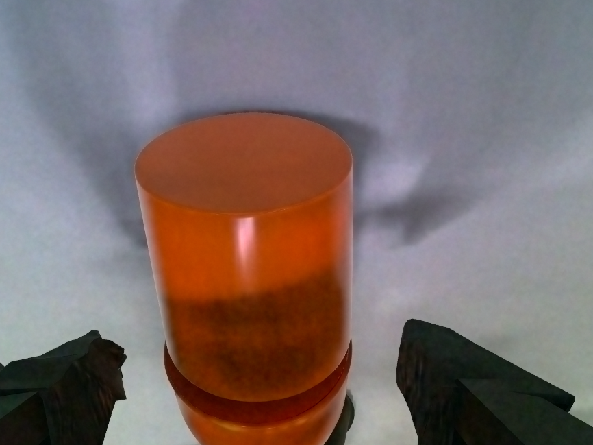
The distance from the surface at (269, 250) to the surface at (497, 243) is 7 centimeters.
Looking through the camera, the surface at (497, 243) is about 12 centimeters away.
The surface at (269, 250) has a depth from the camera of 7 centimeters.
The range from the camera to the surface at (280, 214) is 6 centimeters.
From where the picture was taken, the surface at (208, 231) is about 7 centimeters away.
